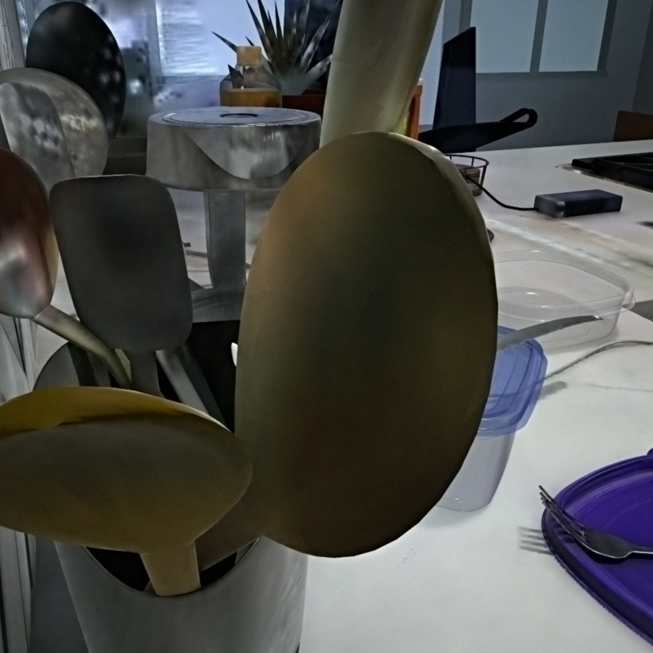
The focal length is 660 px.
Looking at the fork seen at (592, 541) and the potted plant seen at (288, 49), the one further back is the potted plant.
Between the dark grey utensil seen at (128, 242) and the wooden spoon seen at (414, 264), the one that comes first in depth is the wooden spoon.
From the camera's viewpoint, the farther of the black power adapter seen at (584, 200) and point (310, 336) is the black power adapter seen at (584, 200).
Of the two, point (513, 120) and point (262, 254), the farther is point (513, 120).
